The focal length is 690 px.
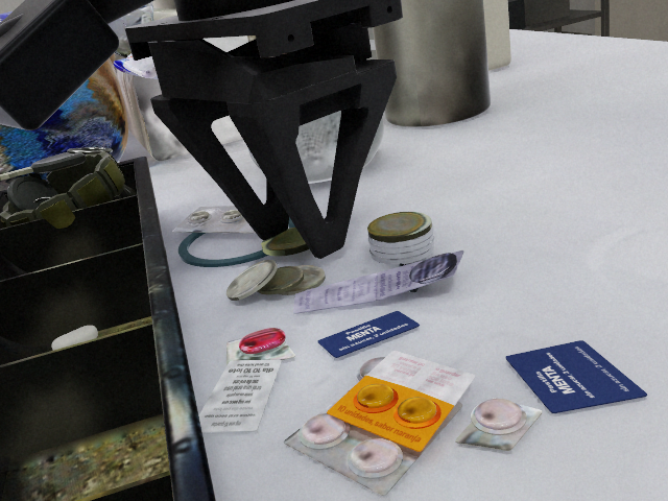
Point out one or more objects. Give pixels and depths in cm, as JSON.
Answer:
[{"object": "teal flat ring", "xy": [189, 257], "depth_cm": 32.1}, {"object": "dark blue packet", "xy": [567, 377], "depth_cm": 19.8}, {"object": "silver coin", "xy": [247, 277], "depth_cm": 28.3}]

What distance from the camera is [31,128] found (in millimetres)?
204

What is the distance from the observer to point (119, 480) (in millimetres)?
186

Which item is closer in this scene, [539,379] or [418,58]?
[539,379]

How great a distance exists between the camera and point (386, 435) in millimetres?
183

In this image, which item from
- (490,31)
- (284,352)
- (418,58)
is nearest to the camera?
(284,352)

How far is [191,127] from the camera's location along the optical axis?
28.3 centimetres

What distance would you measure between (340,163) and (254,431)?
0.12m

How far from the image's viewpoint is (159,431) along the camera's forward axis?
0.20 meters

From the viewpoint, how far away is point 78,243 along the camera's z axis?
322 mm

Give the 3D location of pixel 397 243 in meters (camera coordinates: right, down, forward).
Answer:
(0.025, -0.003, 0.278)

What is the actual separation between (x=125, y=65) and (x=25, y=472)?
1.041ft

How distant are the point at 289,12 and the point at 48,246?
17.3 centimetres

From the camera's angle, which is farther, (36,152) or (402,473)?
(36,152)

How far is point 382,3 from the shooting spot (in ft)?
0.80

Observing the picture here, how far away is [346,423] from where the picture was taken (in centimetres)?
19.3

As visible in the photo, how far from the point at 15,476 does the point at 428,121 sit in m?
0.34

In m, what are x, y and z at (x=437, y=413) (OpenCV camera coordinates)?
(0.028, 0.044, 0.186)
